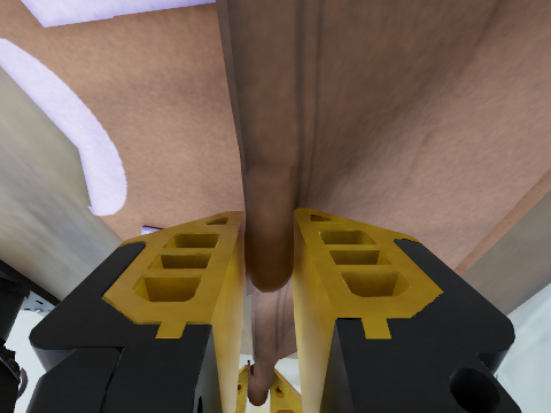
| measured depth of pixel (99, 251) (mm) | 386 |
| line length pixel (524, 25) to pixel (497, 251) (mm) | 241 |
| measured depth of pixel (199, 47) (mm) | 175 |
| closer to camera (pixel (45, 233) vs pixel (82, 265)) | pixel (45, 233) |
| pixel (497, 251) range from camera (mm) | 317 |
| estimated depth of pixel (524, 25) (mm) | 113 |
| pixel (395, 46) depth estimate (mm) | 96 |
